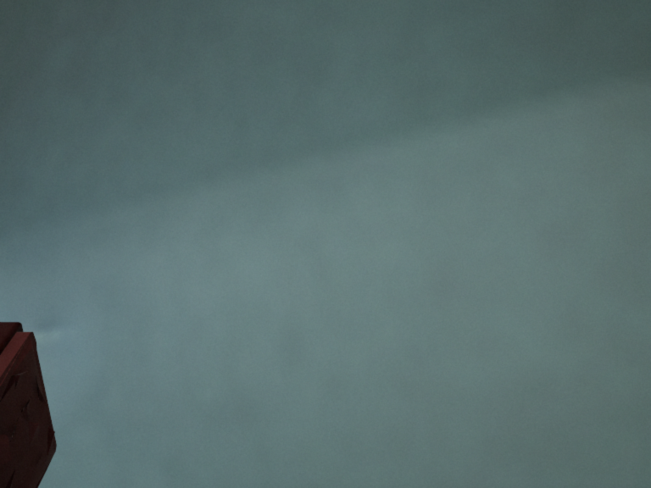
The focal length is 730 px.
Tell me how far into the scene pixel [53, 443] sits, measured from the camera. Reply in plain English.
Somewhere near 10.7 cm.

Using depth, how far is pixel [13, 337] from pixel [53, 443]? Reply in plain English.
About 1.9 cm.

Estimate the camera's range to pixel [13, 337]. Reply in plain English.
Pixel [13, 337] sits about 9.8 cm away.

How much distance separates the camera from pixel [25, 367]? Reply in plain English.
The camera is 9.7 cm from pixel [25, 367].

how far away is pixel [26, 425] from the camera in this shot
Reply in plain English.
Around 9.7 cm.

Straight-line distance, pixel [15, 454] to pixel [26, 425]? Reply in plain English.
Just about 0.5 cm.

please estimate depth for pixel [15, 454]
Reply in plain English.
The camera is 9.4 cm from pixel [15, 454].

How far does the camera sit from pixel [52, 429]? Reply in plain English.
I'd say 10.5 cm.

